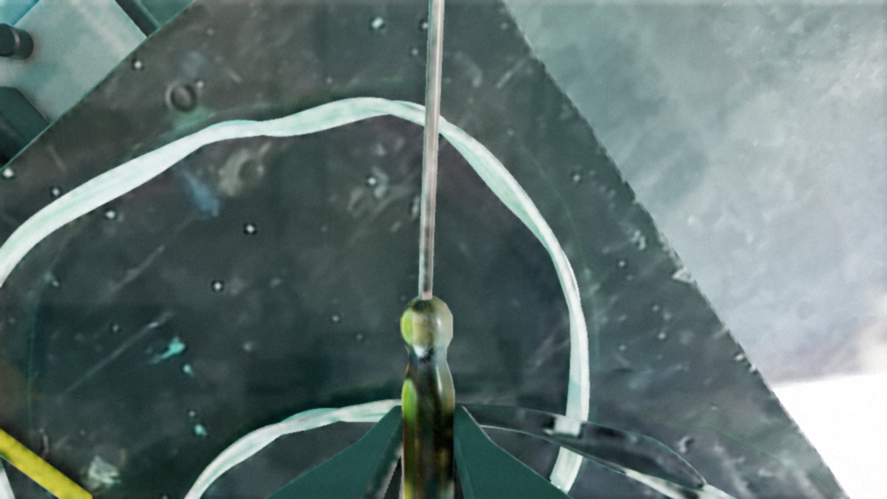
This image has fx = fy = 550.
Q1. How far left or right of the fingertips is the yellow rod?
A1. 14.3 cm to the left or so.

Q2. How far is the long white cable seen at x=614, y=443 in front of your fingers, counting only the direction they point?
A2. 1.7 cm ahead.

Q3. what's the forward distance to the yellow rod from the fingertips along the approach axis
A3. About 3.5 cm, forward only.

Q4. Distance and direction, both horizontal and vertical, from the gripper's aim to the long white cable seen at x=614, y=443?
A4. Translate 6.0 cm to the right and 2.0 cm down.

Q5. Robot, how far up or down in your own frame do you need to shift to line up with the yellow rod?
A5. Just 5.1 cm down.

